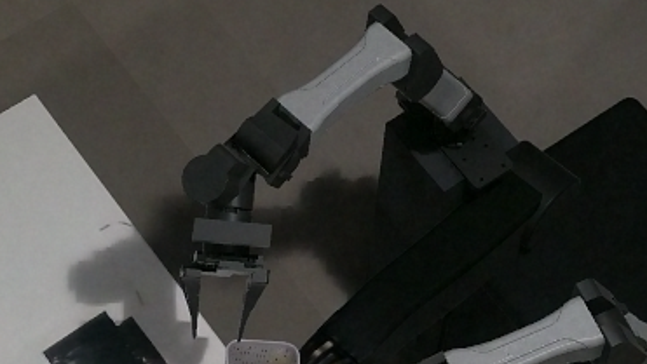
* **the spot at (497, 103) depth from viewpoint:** 3.7 meters
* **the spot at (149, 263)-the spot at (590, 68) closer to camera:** the spot at (149, 263)
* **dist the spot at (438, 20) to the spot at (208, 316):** 0.8 meters
